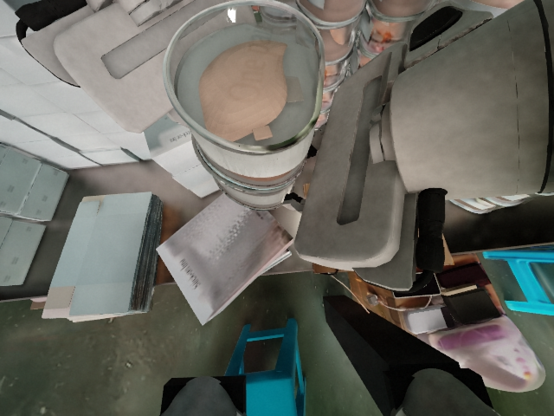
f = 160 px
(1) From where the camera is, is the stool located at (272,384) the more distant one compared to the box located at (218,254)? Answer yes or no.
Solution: yes
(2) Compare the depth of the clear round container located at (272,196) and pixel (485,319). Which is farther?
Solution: pixel (485,319)
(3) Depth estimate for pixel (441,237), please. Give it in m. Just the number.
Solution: 0.085
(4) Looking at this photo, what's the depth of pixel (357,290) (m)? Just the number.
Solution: 0.952
